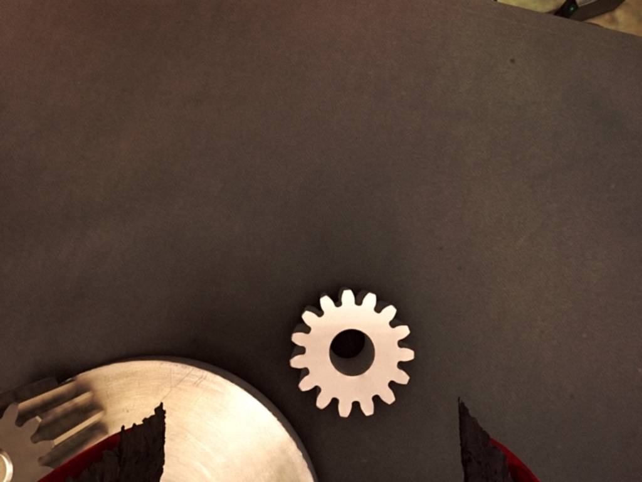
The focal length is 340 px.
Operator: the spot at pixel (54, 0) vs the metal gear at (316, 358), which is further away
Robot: the spot at pixel (54, 0)
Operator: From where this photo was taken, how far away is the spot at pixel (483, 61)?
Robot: 0.153 m
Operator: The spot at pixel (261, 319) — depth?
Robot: 0.140 m
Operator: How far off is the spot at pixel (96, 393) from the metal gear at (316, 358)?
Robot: 0.088 m
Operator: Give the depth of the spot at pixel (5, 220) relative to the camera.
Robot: 0.145 m
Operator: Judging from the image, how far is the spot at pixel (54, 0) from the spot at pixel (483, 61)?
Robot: 0.199 m
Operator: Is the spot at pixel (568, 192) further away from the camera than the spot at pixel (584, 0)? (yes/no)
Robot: no
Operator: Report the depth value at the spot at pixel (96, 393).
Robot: 0.130 m
